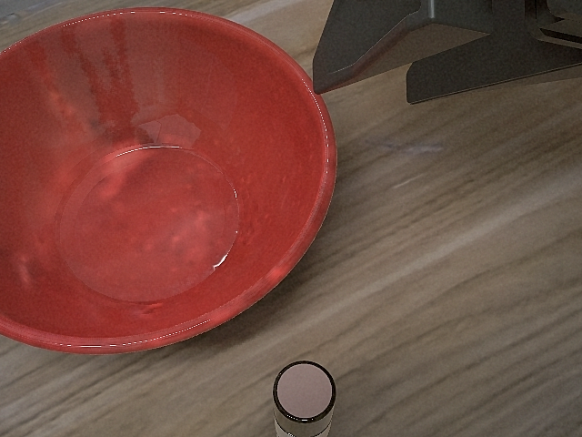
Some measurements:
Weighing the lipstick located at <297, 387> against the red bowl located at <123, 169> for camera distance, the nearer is the lipstick.
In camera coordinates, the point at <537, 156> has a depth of 323 mm.
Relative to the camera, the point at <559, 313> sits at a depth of 280 mm.
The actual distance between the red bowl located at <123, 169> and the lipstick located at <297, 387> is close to 168 mm.
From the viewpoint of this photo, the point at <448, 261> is 292 mm away.
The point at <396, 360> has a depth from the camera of 269 mm.
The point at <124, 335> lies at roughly 231 mm from the camera.
